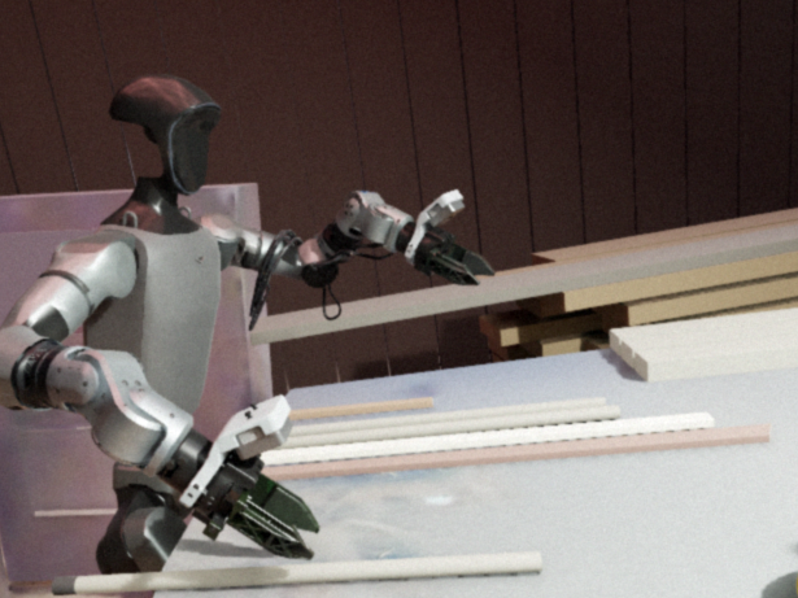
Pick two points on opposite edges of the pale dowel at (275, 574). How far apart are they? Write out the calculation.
Actual span: about 43.0 cm
Opposite edges: (52, 585), (541, 561)
Apparent span = sqrt((541 - 52)^2 + (585 - 561)^2) = 490 px
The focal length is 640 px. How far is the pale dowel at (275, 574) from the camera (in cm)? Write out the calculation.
Depth = focal length * actual span / apparent span = 640 * 43.0 / 490 = 56.2 cm
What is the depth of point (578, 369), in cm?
94.5
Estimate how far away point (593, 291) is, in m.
1.47
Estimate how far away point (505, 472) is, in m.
0.68
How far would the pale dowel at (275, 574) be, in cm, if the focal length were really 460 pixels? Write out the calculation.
Depth = focal length * actual span / apparent span = 460 * 43.0 / 490 = 40.4 cm
